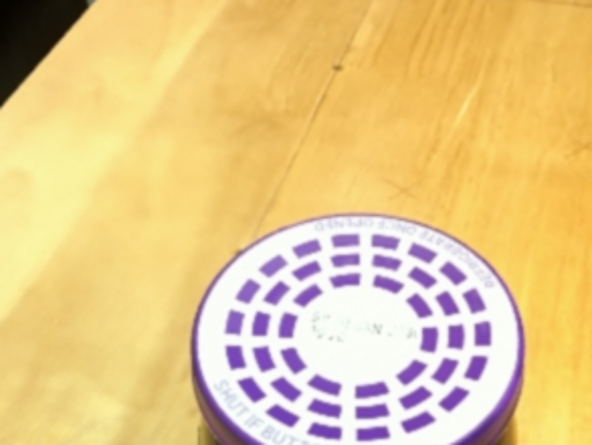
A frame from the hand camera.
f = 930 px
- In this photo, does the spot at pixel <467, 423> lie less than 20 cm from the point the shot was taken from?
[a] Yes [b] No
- a
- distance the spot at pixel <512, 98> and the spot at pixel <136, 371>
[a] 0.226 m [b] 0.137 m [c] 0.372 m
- a
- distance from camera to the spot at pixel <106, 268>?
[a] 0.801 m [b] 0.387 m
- b
